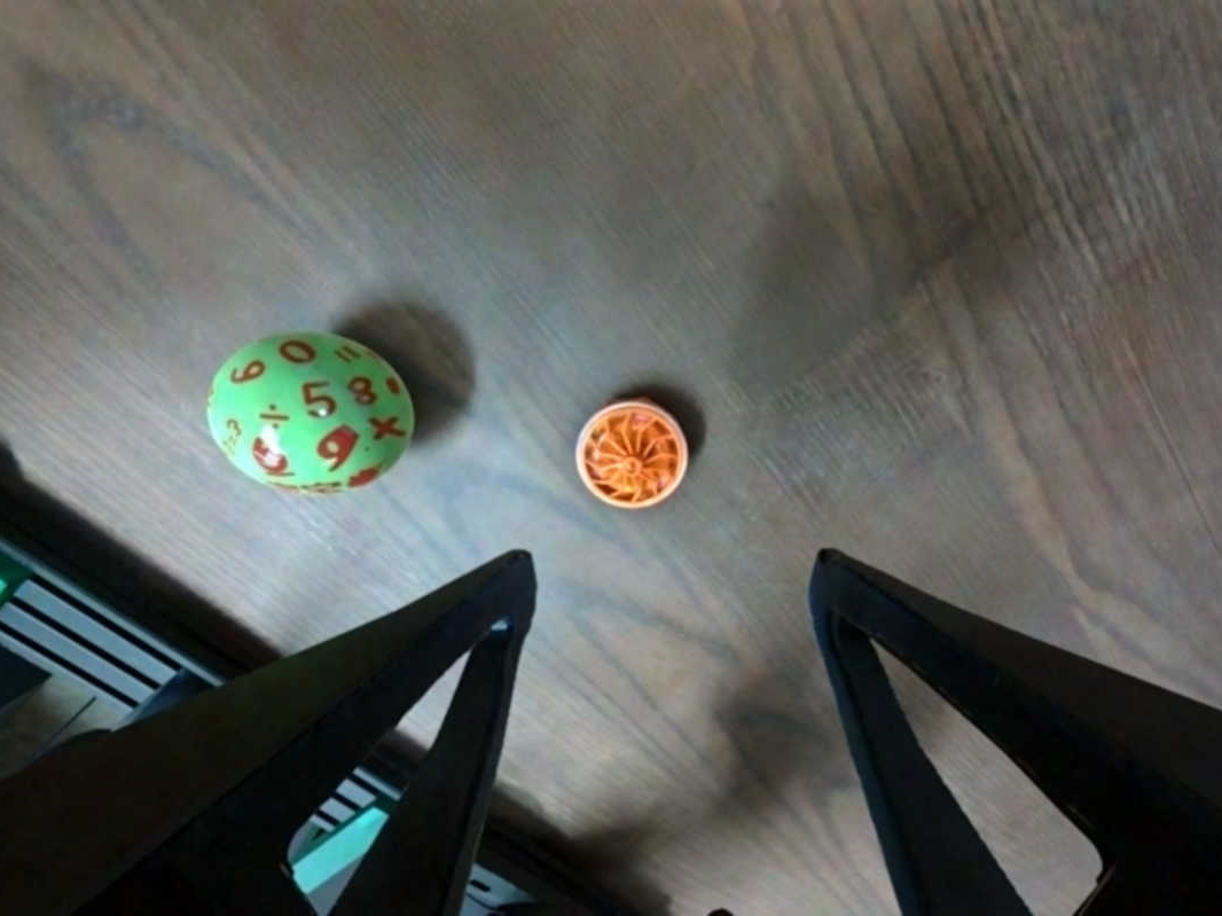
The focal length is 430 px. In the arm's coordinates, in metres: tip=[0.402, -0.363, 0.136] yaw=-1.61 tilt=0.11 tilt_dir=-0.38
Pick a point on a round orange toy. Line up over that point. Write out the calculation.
Round orange toy: pixel (637, 451)
Going straight down, the gripper lands at: (655, 440)
Offset right in the image ≈ -0.008 m
Offset up in the image ≈ -0.002 m
Image right, in the arm's axes = (cos(yaw), sin(yaw)) = (cos(-1.61), sin(-1.61)) = (-0.039, -0.999)
Image up, in the arm's axes = (-sin(yaw), cos(yaw)) = (0.999, -0.039)
Move = offset right * image right + offset up * image up = -0.008 * (-0.039, -0.999) + (-0.002) * (0.999, -0.039) = (-0.002, 0.008) m
Goal = tip + move = (0.402, -0.363) + (-0.002, 0.008) = (0.400, -0.355) m
Distance to move = sqrt((-0.002)^2 + 0.008^2) = 0.008 m
Lined up to begin with (within 0.02 m)? 0.008 < 0.02, so yes
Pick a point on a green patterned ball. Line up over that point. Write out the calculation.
Green patterned ball: pixel (297, 420)
Going straight down, the gripper lands at: (655, 440)
Offset right in the image ≈ -0.125 m
Offset up in the image ≈ 0.020 m
Image right, in the arm's axes = (cos(yaw), sin(yaw)) = (cos(-1.61), sin(-1.61)) = (-0.039, -0.999)
Image up, in the arm's axes = (-sin(yaw), cos(yaw)) = (0.999, -0.039)
Move = offset right * image right + offset up * image up = -0.125 * (-0.039, -0.999) + 0.020 * (0.999, -0.039) = (0.025, 0.124) m
Goal = tip + move = (0.402, -0.363) + (0.025, 0.124) = (0.427, -0.239) m
Distance to move = sqrt(0.025^2 + 0.124^2) = 0.126 m
Lined up to begin with (within 0.02 m)? 0.126 >= 0.02, so no
